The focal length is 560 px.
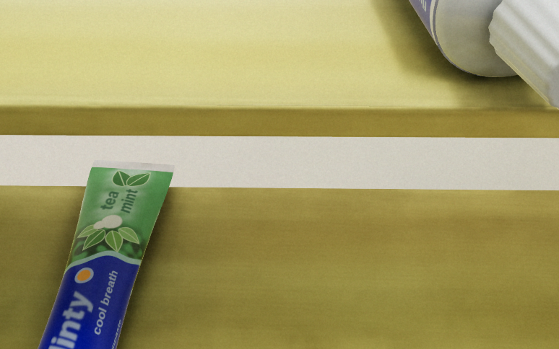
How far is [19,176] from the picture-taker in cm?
46.3

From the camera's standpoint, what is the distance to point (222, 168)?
1.408ft

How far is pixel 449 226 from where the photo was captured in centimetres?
32.7

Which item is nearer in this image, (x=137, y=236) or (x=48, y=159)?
(x=137, y=236)

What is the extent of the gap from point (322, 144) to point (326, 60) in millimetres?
293

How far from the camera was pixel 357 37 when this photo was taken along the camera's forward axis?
0.129m

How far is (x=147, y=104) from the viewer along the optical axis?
0.346 ft

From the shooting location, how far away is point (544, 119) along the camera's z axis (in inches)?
4.59

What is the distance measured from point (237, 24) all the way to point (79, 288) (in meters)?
0.160

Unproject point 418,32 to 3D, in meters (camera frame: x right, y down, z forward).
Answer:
(0.031, -0.033, 0.132)

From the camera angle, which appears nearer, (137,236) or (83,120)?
(83,120)

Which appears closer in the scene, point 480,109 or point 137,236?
point 480,109

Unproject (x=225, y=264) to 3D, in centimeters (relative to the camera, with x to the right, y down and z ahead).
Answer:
(-2.9, 4.7, 29.3)

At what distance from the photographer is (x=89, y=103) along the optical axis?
0.104 m

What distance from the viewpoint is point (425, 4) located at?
4.43 inches

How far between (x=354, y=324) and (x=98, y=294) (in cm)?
12.1

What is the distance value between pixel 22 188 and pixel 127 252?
100mm
